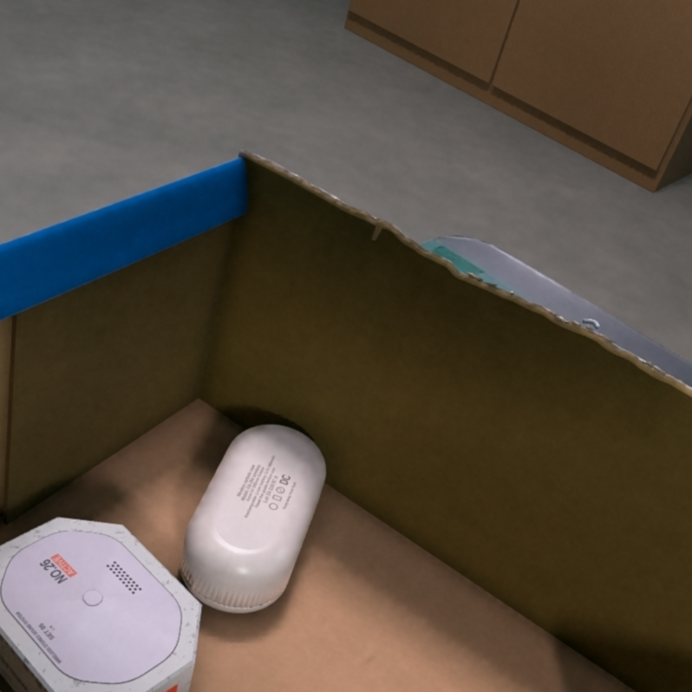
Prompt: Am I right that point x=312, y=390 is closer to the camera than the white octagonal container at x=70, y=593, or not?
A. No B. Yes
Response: A.

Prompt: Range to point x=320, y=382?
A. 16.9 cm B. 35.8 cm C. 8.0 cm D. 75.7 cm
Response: B.

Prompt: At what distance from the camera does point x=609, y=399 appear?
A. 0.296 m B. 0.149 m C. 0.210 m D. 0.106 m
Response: A.

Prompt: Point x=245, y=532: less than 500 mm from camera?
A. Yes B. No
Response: A.

